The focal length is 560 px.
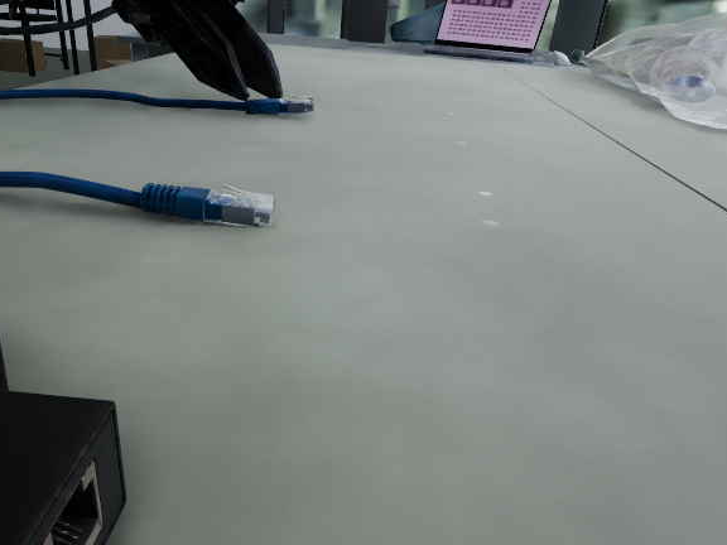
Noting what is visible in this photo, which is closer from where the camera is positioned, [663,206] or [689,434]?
[689,434]

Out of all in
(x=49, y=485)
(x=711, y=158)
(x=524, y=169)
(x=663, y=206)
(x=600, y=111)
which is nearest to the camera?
(x=49, y=485)

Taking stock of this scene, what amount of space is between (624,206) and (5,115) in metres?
0.31

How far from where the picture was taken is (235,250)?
164mm

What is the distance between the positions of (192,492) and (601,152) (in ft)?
1.04

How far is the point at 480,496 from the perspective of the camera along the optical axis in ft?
0.29

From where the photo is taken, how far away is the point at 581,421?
10.9 centimetres

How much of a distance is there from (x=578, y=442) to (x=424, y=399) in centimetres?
2.8

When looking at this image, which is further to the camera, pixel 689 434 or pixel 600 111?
pixel 600 111

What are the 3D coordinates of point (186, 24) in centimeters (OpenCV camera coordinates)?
(-10.1, -14.1, 31.6)

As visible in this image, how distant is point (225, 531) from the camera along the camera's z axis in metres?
0.08

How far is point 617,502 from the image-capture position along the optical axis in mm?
91

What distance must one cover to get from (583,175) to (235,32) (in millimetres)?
240

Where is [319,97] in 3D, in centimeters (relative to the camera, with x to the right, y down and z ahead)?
(-3.4, -13.4, 43.0)

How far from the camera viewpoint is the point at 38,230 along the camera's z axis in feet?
0.54

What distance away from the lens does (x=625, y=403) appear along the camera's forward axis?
11.6cm

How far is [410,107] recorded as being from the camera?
0.42 metres

